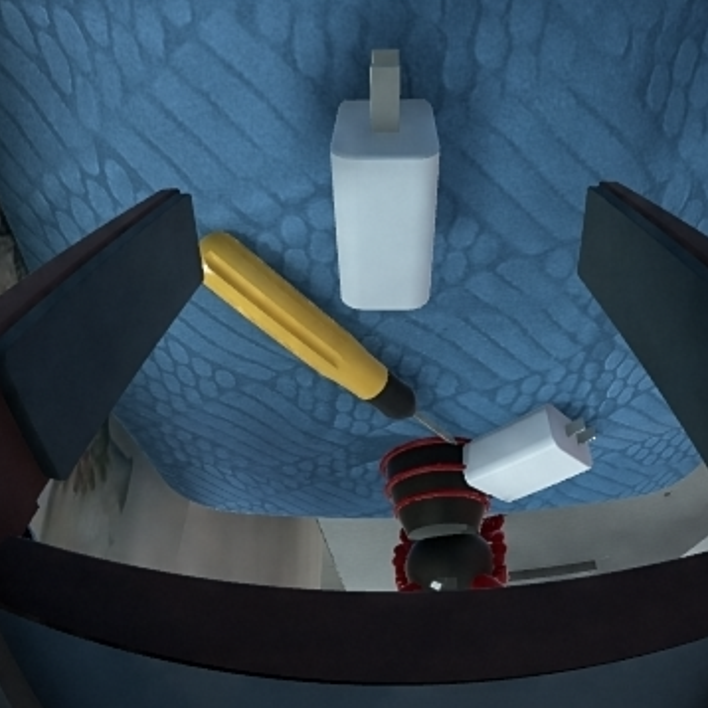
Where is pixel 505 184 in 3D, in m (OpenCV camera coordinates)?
(0.044, -0.049, 0.137)

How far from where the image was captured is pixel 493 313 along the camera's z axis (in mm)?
184

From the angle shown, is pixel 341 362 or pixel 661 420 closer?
pixel 341 362

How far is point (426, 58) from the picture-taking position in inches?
4.28

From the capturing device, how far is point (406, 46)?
0.11 meters

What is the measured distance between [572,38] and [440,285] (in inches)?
3.70

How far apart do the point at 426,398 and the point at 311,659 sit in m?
0.21

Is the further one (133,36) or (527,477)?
(527,477)

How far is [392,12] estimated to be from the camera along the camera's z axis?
10.1cm

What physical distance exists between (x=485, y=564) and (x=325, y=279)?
0.535 feet

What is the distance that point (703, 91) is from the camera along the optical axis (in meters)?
0.11

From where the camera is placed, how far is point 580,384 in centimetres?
21.1

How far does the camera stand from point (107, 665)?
1.9 centimetres

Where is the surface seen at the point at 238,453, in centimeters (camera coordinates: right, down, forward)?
(-6.4, 5.7, 27.5)

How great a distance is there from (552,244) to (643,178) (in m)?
0.04

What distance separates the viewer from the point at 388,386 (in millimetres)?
198

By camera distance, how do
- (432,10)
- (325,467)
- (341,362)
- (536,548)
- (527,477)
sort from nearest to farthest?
(432,10) < (341,362) < (527,477) < (325,467) < (536,548)
